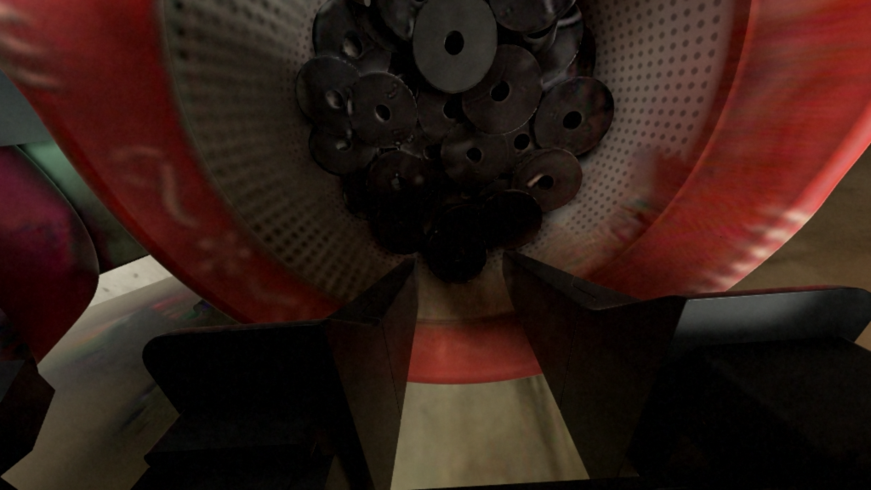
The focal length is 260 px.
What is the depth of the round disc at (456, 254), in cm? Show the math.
Actual size: about 3.1 cm
Edges: (456, 222), (456, 283)
Size in the image = 283 - 222 = 61 px
Distance from the camera = focal length * actual size / size in the image = 260 * 3.1 / 61 = 13.2 cm
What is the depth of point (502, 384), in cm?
24.1
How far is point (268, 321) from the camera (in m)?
0.094
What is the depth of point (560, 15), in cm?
8.5
